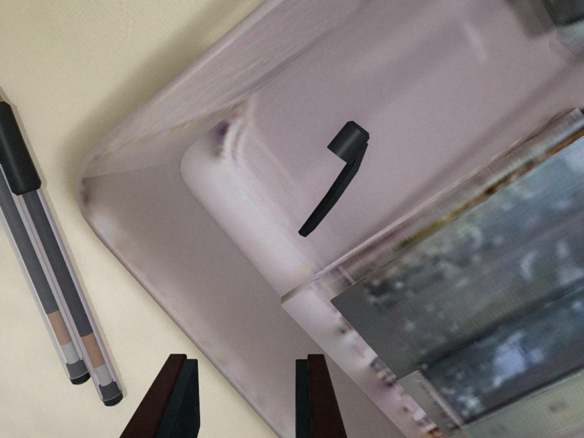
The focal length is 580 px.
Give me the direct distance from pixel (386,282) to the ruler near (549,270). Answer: 6 centimeters
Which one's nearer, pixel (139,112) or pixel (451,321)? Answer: pixel (139,112)
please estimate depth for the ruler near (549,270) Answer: 21 centimeters
